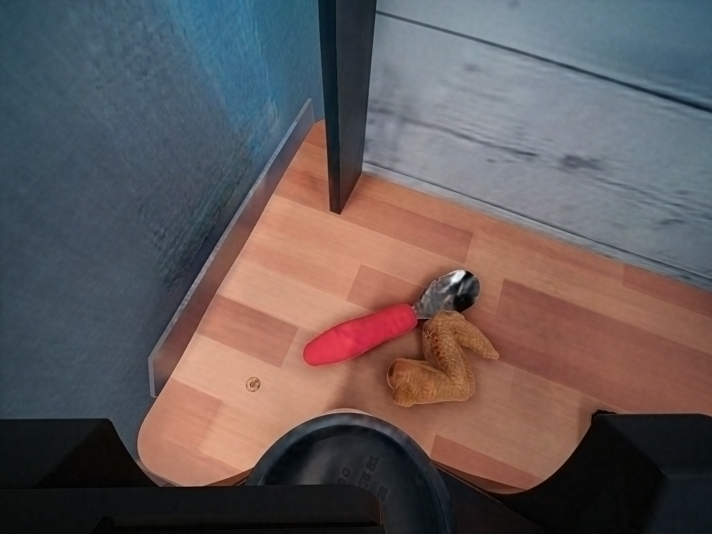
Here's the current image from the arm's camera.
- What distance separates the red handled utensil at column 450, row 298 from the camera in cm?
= 21.9
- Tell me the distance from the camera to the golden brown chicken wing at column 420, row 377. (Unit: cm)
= 17.7
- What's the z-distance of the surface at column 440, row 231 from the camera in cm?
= 24.0
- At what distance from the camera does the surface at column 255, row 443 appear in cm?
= 18.4
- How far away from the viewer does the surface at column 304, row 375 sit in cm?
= 19.9
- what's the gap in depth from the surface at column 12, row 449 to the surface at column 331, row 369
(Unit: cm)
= 16.1
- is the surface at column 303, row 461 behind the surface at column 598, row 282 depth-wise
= Nope
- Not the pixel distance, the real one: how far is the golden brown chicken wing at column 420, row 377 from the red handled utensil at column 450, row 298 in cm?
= 6.7
